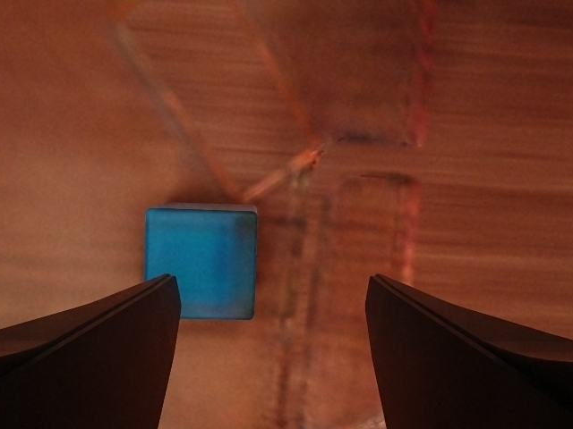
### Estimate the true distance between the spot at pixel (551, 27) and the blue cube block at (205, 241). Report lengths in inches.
5

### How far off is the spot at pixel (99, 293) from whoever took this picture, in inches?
7

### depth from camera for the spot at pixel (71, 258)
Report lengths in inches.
7

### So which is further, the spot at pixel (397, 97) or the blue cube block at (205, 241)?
spot at pixel (397, 97)

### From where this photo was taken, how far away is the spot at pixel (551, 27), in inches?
7

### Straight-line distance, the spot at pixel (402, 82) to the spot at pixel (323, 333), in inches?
3

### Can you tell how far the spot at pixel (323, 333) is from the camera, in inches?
7

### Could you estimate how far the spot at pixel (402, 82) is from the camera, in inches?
7

